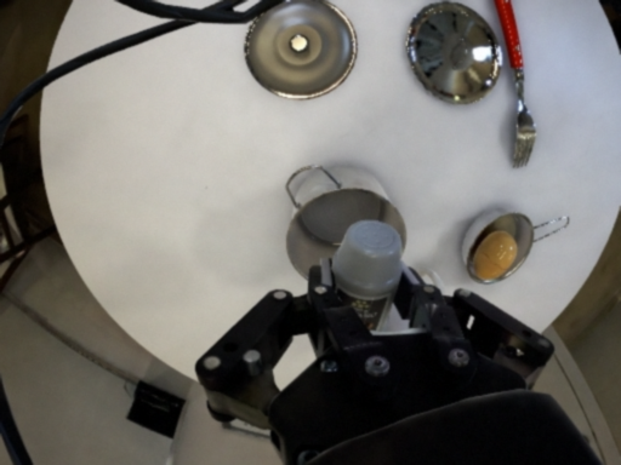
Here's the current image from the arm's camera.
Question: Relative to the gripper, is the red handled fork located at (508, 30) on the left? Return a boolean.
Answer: false

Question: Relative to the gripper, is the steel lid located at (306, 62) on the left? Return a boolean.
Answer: true

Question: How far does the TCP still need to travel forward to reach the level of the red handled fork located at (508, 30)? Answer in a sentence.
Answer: Counting only the direction the gripper points, the red handled fork located at (508, 30) is ahead of the jaw tips by 0.053 m.

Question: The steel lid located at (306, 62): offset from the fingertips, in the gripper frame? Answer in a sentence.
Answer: The fingertips will meet the steel lid located at (306, 62) after a gripper-frame move of 0.034 m to the left, 0.147 m up and 0.069 m forward.

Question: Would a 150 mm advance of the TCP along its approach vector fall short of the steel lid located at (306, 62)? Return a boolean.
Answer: false

